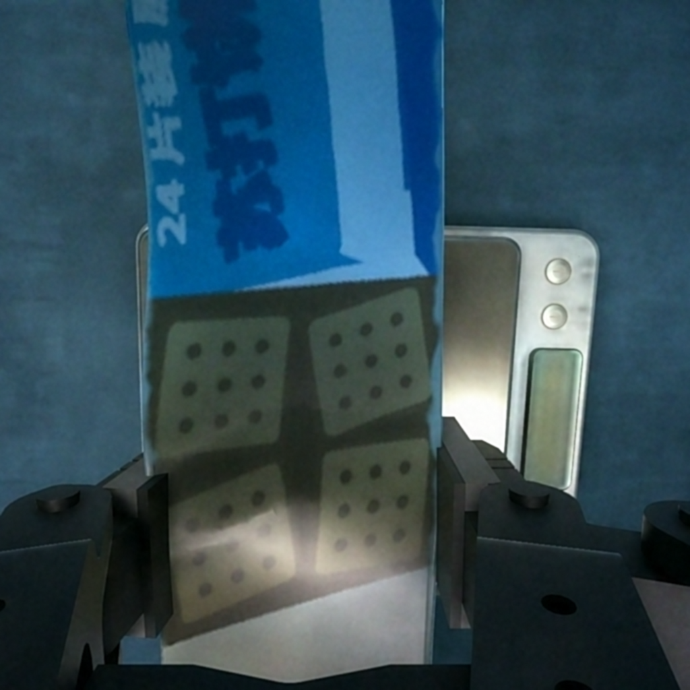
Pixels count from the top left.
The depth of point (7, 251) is 0.160 metres.
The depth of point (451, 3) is 0.151 metres.
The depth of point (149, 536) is 0.077 metres.
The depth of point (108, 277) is 0.161 metres.
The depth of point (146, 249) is 0.142 metres.
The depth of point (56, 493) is 0.069 metres.
